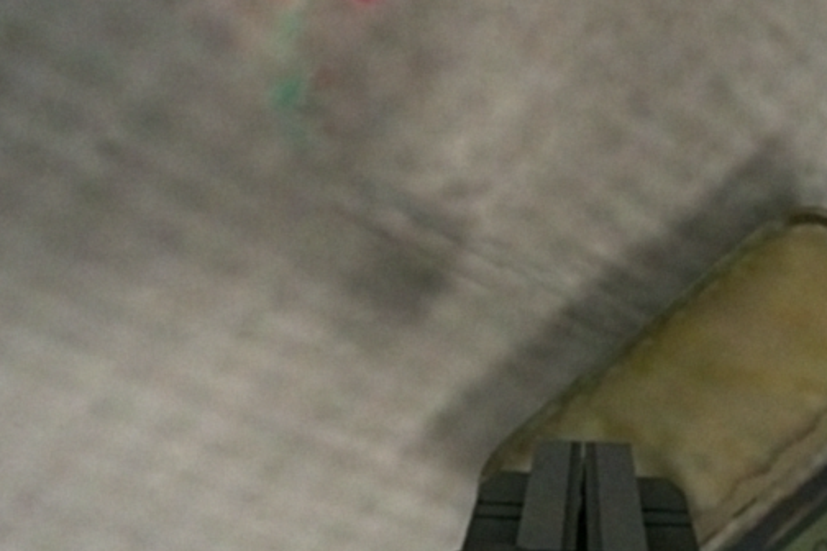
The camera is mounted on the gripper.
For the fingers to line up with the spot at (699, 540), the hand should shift 2 cm right.
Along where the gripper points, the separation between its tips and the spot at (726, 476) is 3 cm.
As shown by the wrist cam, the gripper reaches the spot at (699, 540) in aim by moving down.
